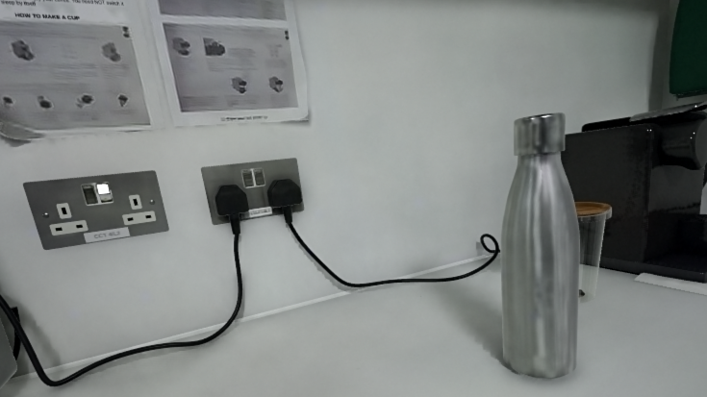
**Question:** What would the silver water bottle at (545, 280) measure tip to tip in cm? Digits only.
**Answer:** 21.3

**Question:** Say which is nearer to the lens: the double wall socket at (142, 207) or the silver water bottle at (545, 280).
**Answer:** silver water bottle

